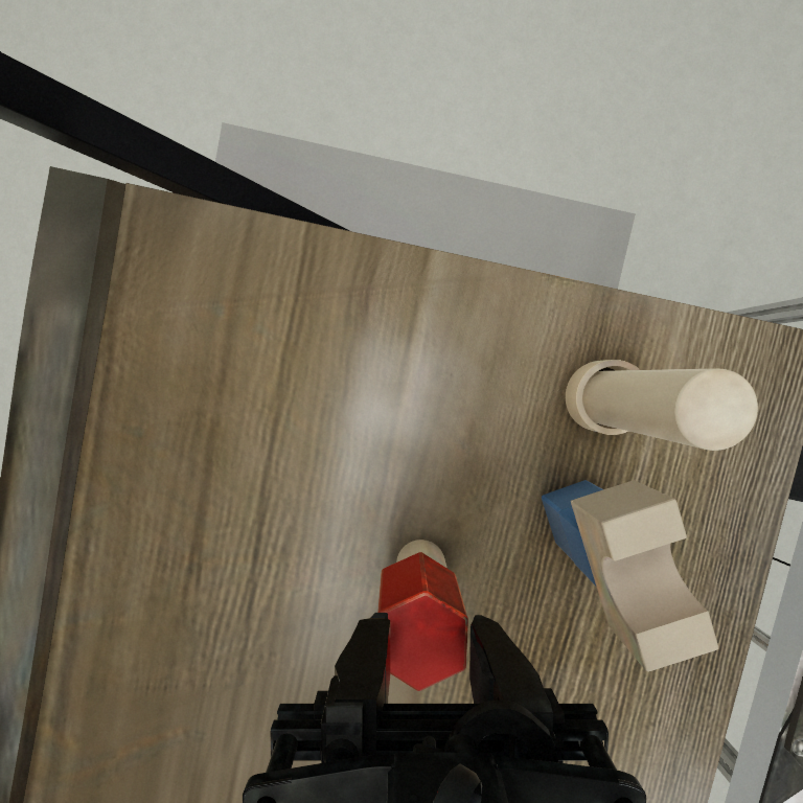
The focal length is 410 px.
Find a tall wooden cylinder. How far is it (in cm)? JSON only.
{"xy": [606, 398], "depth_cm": 19.6}
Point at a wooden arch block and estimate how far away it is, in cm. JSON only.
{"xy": [636, 612], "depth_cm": 16.3}
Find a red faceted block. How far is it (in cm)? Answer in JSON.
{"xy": [411, 595], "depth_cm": 17.2}
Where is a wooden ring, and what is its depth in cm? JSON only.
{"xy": [574, 399], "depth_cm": 22.3}
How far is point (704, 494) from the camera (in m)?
0.241
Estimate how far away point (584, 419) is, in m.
0.221
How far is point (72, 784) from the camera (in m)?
0.247
